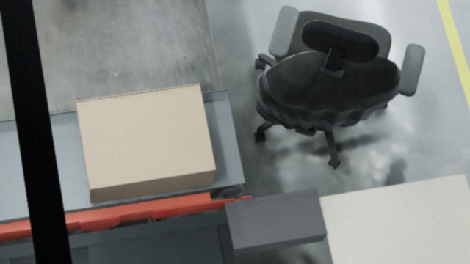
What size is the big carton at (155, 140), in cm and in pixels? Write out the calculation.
Actual size ≈ 48.2 cm
Edge pixels: (82, 152), (209, 132)
Size in the image = sqrt((209 - 82)^2 + (152 - 132)^2) = 129 px
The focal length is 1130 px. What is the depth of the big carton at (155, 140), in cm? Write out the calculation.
Depth = focal length * actual size / size in the image = 1130 * 48.2 / 129 = 422.2 cm
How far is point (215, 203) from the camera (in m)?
4.420
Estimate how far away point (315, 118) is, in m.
4.650
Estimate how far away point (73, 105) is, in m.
4.491
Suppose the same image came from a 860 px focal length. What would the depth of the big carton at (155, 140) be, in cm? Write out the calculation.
Depth = focal length * actual size / size in the image = 860 * 48.2 / 129 = 321.3 cm
